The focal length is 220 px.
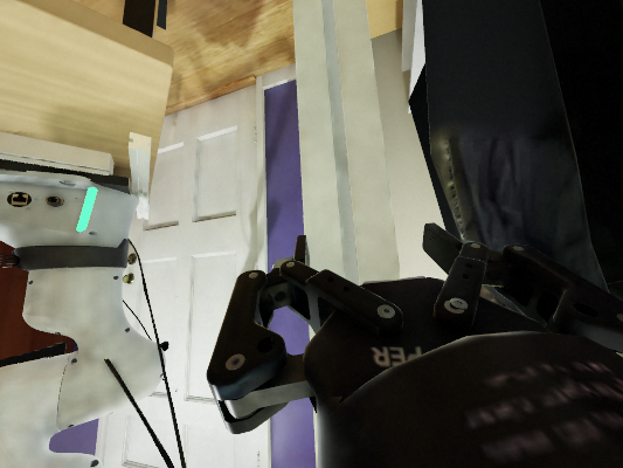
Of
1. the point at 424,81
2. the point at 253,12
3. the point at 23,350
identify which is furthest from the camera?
the point at 23,350

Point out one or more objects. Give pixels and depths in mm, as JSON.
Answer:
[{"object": "closet door", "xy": [365, 125], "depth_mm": 205}]

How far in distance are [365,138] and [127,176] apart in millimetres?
516

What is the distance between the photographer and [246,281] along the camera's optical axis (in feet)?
0.35

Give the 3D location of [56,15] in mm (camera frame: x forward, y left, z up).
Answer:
(204, 214, 185)

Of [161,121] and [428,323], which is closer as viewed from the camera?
[428,323]

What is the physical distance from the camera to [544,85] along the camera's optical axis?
0.33 m

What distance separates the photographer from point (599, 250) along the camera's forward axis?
1.105ft

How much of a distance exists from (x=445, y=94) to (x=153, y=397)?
1.66 meters

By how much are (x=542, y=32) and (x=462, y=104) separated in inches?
6.94

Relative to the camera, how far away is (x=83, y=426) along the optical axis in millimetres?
1299

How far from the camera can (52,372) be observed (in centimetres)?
35.9

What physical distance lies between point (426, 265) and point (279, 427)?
2.846 ft

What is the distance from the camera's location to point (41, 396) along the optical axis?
340 millimetres

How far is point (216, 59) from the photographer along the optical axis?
1.11 meters

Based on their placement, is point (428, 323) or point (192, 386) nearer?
point (428, 323)

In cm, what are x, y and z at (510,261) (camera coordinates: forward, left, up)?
(10.3, -10.2, -1.4)

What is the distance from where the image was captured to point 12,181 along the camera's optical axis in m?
0.36
